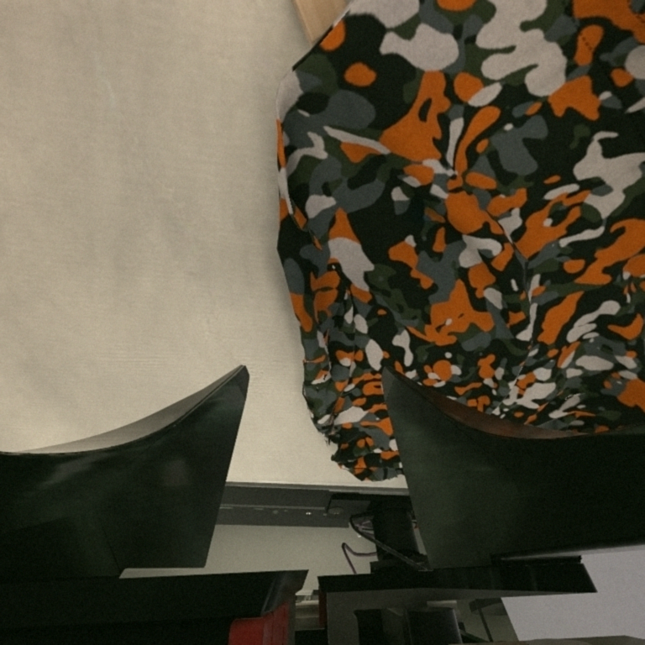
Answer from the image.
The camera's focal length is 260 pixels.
distance from camera to pixel (415, 601)? Roughly is fine. Answer in a sentence. Answer: It's 2 inches away.
how far away is pixel (238, 398) from the camera in this shot
Roughly is fine. Answer in a sentence. Answer: It's 5 inches away.
how far away is pixel (318, 637) from the camera in this shot
Roughly is fine. Answer in a sentence. Answer: It's about 3 inches away.
From this vantage point, how far off is pixel (291, 88)? Roughly is fine. Answer in a sentence. Answer: Pixel (291, 88) sits about 4 inches away.
How far into the scene is pixel (381, 226), counting from the camera? Roughly is fine. Tell me briefly. Answer: Roughly 7 inches.
Estimate the camera's range to pixel (351, 166). Roughly is fine. Answer in a sentence. Answer: I'd estimate 6 inches.
